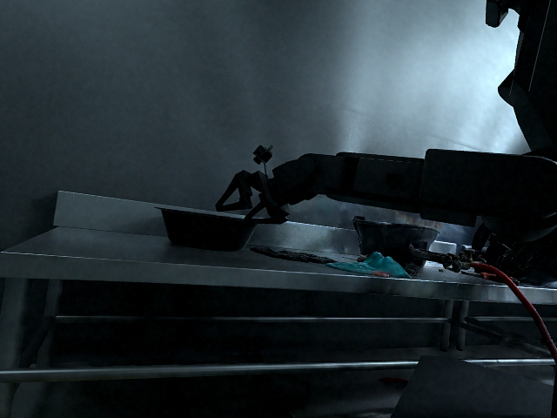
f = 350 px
Between the black gas burner at x=382, y=236 and the round black container at x=233, y=234, the one that comes first in depth is the round black container.
distance from the round black container at x=233, y=234 to the black gas burner at x=382, y=236 is roughly 621 millimeters
The distance from the camera to the teal bag at x=380, y=267 is 973 millimeters.
The z-distance from the camera to pixel x=150, y=293 is 1268 millimeters.
Taking depth into account, the red hose at x=547, y=340 and the teal bag at x=380, y=267 are 471 millimeters apart.
